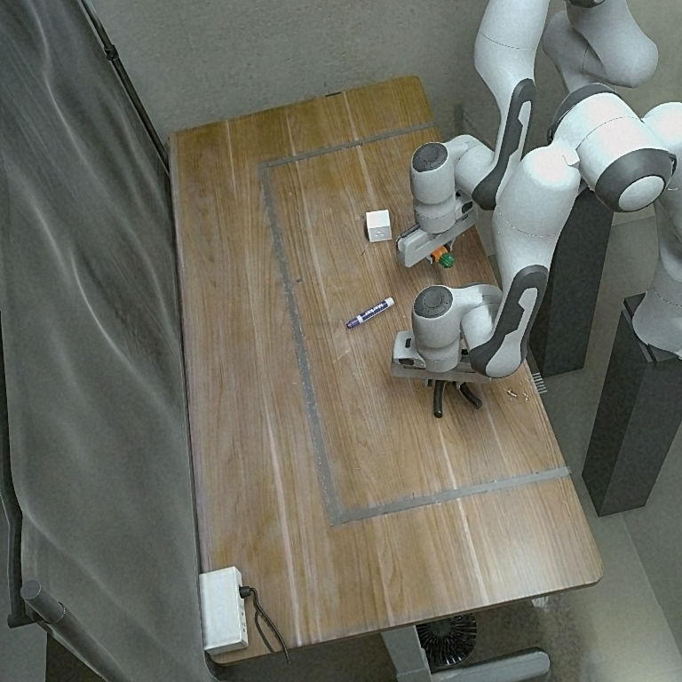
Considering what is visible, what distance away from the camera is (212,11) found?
2012mm

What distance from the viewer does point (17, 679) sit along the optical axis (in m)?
2.180

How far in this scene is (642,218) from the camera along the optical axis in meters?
2.956

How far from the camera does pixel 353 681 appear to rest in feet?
7.242

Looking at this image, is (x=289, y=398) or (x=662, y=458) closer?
(x=289, y=398)

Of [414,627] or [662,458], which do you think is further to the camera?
[662,458]

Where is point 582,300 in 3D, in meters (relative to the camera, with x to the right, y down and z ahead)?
(0.703, -0.118, 2.317)

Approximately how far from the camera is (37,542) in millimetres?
699

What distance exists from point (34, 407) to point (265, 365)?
981 millimetres

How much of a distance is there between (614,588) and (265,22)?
5.948 feet

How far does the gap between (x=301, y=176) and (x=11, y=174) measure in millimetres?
1158

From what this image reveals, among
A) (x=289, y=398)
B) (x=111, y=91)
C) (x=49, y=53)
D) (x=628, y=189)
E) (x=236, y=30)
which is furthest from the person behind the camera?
(x=236, y=30)

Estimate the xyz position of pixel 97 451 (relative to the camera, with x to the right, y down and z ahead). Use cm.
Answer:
(-30.9, 14.0, 100.9)

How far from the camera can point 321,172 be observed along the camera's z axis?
2.098m

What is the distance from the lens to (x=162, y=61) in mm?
2099

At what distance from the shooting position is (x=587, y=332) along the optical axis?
246.5 centimetres

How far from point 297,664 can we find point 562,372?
1.243 metres

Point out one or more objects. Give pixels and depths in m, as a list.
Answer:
- white power outlet box (220,609): 1.441 m
- white cube (382,233): 1.913 m
